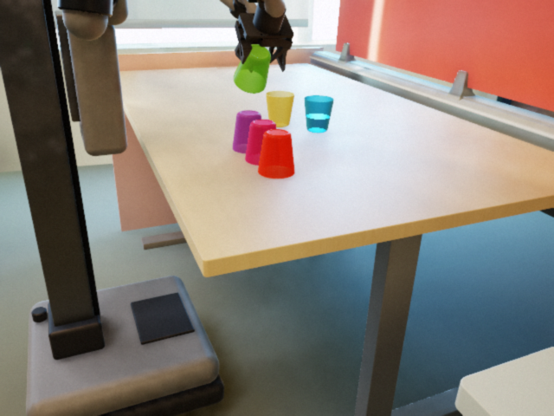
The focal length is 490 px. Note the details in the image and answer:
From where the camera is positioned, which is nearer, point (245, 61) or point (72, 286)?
point (245, 61)

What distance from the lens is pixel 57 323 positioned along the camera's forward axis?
126.3cm

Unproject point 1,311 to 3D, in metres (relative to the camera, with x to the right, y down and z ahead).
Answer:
(-0.988, 0.371, 1.756)

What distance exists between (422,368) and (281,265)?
0.740 meters

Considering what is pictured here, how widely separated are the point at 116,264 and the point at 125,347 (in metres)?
0.792

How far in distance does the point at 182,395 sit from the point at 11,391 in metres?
0.540

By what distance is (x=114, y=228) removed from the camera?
7.703ft

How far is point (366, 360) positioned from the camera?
118.4 centimetres

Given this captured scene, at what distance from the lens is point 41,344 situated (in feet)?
4.352

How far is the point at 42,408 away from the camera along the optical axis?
45.10 inches

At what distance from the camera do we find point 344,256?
85.16 inches

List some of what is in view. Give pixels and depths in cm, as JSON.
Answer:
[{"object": "yellow plastic cup", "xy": [283, 105], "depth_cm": 129.1}, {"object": "blue plastic cup", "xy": [323, 110], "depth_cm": 125.2}, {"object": "red plastic cup", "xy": [272, 163], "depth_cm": 98.0}, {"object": "green plastic cup", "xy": [254, 71], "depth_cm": 105.7}]

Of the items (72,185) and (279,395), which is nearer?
(72,185)

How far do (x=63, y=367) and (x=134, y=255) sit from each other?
2.970 feet

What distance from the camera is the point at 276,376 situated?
1.505 meters

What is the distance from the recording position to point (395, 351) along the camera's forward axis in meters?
1.167

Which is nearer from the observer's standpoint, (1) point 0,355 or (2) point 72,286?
(2) point 72,286

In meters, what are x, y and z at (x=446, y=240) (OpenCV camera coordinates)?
(0.803, 0.154, 2.325)
